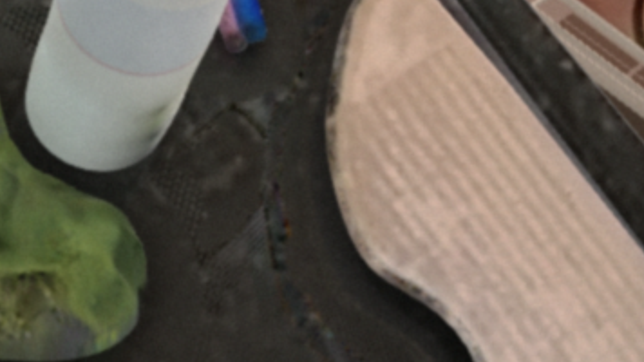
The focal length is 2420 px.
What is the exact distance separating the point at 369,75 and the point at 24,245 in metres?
0.17

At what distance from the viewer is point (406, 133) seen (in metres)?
1.01

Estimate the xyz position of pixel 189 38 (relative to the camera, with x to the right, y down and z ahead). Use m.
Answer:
(-0.049, -0.052, 0.888)

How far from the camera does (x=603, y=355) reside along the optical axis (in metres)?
0.99

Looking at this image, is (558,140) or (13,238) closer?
(13,238)

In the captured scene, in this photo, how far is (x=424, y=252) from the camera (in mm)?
993

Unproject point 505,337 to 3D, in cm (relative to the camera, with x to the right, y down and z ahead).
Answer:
(7.5, 6.4, 98.6)

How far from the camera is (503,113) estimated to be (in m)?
1.03

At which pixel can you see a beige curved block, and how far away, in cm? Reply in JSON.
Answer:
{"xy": [612, 346], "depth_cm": 99.8}

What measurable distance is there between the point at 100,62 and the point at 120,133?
56mm

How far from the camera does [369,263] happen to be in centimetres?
98.7

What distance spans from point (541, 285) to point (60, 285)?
204 mm

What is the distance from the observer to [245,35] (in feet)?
3.37

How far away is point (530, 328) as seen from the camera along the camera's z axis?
99.1 cm

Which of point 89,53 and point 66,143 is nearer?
point 89,53

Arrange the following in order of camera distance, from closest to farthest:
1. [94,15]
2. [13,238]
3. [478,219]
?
[94,15] < [13,238] < [478,219]

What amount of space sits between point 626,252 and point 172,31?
0.24 meters

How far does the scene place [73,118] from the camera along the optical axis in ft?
3.12
